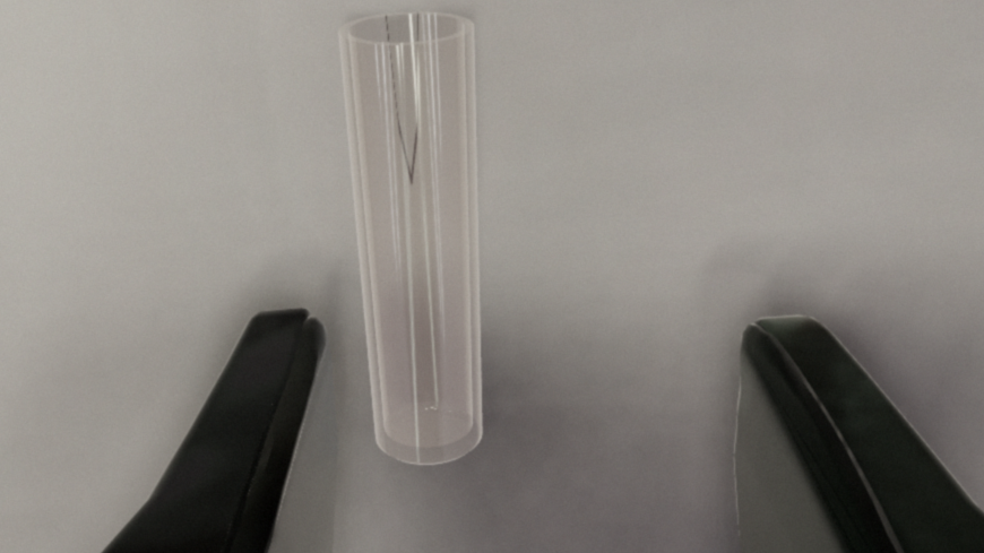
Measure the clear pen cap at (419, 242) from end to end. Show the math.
Physical span: about 3.6 cm
Edges: (405, 12), (433, 464)
Apparent span = sqrt((433 - 405)^2 + (464 - 12)^2) = 453 px
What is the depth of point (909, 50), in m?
0.101
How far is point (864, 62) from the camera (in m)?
0.101
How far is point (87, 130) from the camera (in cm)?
9.7
